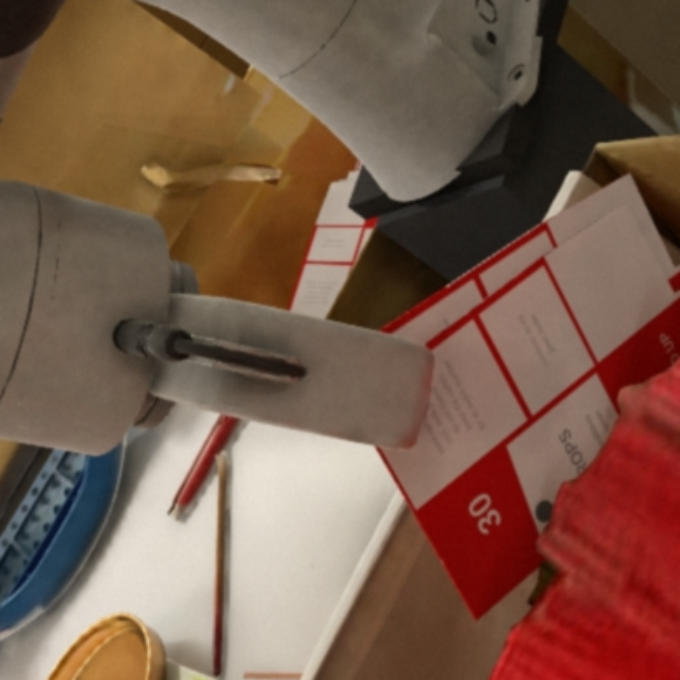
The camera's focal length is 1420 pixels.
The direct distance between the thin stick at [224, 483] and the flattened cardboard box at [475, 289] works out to 54.3 cm.
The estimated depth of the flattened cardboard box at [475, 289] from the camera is 57.8 cm.
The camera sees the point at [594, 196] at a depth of 60.1 cm.
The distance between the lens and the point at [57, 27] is 121.5 cm.
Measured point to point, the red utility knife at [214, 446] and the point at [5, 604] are 23.6 cm apart.
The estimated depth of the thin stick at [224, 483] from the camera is 108.5 cm.
